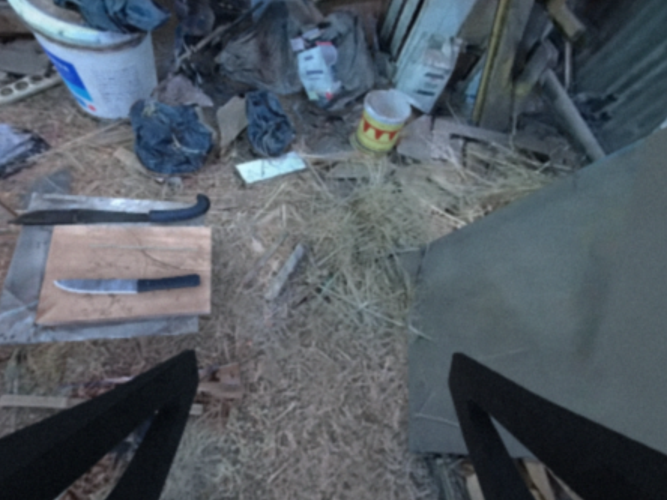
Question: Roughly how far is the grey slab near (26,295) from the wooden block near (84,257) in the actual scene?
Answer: 11.3 cm

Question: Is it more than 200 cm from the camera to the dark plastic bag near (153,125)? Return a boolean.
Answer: False

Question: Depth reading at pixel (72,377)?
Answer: 69.3 cm

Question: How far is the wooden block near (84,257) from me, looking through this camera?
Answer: 59.1 cm

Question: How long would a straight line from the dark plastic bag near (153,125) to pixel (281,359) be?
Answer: 76.1 cm

